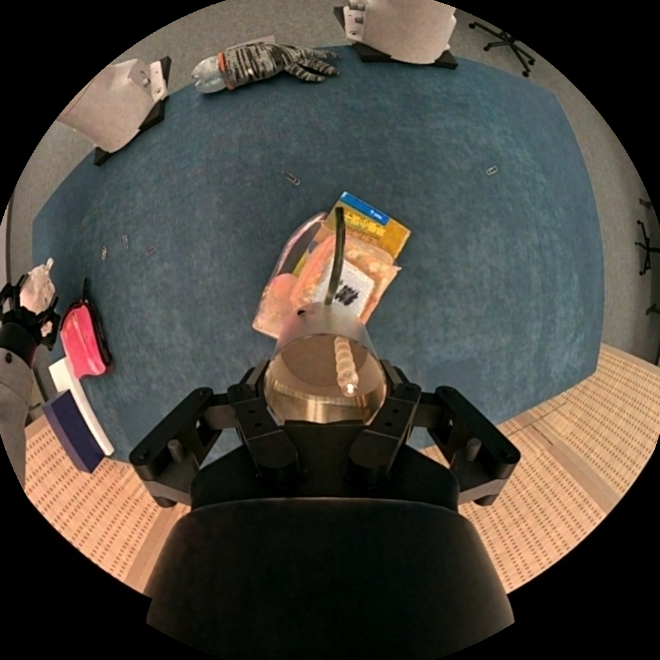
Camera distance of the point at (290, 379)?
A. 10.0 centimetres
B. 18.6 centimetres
B
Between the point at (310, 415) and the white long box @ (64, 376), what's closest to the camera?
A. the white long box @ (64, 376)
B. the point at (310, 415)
B
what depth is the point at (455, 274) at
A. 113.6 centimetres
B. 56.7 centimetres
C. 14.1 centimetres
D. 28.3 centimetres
D
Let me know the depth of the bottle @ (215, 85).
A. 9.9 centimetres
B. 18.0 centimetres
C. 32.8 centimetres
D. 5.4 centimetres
B
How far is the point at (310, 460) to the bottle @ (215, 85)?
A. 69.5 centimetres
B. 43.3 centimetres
B
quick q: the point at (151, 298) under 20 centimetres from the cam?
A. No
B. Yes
A
